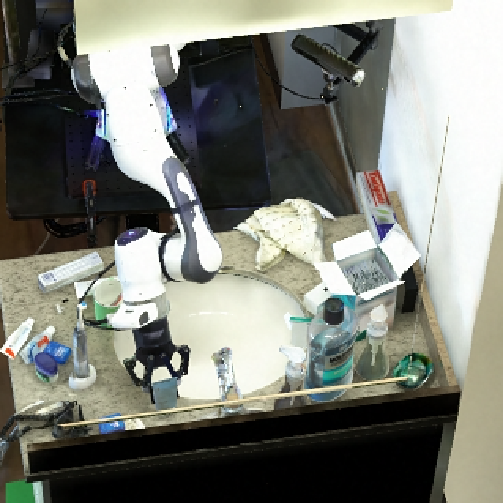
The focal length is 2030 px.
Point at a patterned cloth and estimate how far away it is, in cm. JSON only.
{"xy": [303, 221], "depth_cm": 444.5}
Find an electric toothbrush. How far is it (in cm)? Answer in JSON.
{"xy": [78, 338], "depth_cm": 411.9}
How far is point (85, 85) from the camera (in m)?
4.075
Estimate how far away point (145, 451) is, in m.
4.120
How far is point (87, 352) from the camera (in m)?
4.174
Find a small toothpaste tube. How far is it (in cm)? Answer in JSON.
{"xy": [27, 353], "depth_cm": 427.3}
